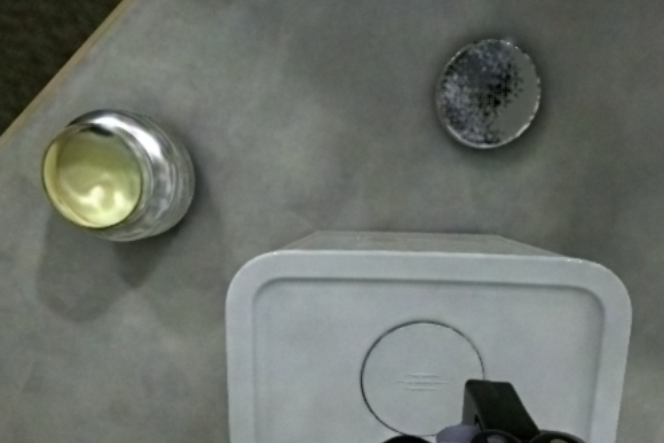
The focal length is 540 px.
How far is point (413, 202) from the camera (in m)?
0.362
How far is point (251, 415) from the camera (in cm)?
22.5
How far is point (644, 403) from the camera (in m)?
0.388
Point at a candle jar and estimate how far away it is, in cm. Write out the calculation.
Position in the image: (100, 166)
Opposite edges: (118, 109), (118, 240)
Size in the image = 240 − 109 = 131 px
Real size ≈ 7.7 cm
Distance from the camera = focal length × real size / size in the image = 540 × 7.7 / 131 = 31.7 cm
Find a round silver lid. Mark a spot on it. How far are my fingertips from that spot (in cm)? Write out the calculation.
Where the fingertips would meet: pixel (485, 408), depth ≈ 16.5 cm
Round silver lid: pixel (474, 91), depth ≈ 33.3 cm
Ahead = object depth − fingertip depth = 33.3 − 16.5 = 16.8 cm
Right of the fingertips ≈ 3.3 cm
Down from the fingertips ≈ -16.1 cm
Distance = √(ahead² + right² + down²) = √(16.8² + 3.3² + (-16.1)²) = 23.5 cm
